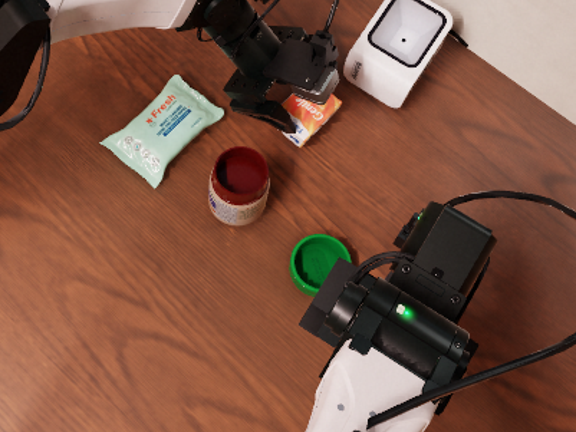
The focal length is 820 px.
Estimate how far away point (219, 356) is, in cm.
87.3
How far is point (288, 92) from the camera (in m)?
1.040
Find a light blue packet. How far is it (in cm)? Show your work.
Position in the image: (183, 124)
Edge pixels: (128, 165), (196, 91)
Apparent size = √((196 − 128)² + (165 − 91)²) = 100 px
True size ≈ 12.4 cm
Depth = focal length × true size ÷ apparent size = 820 × 12.4 ÷ 100 = 101.7 cm
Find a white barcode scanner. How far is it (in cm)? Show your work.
Position in the image: (391, 63)
Edge pixels: (367, 91), (428, 0)
Apparent size = √((428 − 367)² + (91 − 0)²) = 110 px
True size ≈ 13.6 cm
Depth = focal length × true size ÷ apparent size = 820 × 13.6 ÷ 110 = 101.4 cm
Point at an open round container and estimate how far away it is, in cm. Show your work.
Position in the image: (240, 201)
Edge pixels: (239, 146), (239, 225)
Apparent size = 225 − 146 = 79 px
True size ≈ 9.3 cm
Depth = focal length × true size ÷ apparent size = 820 × 9.3 ÷ 79 = 96.5 cm
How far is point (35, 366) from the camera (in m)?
0.849
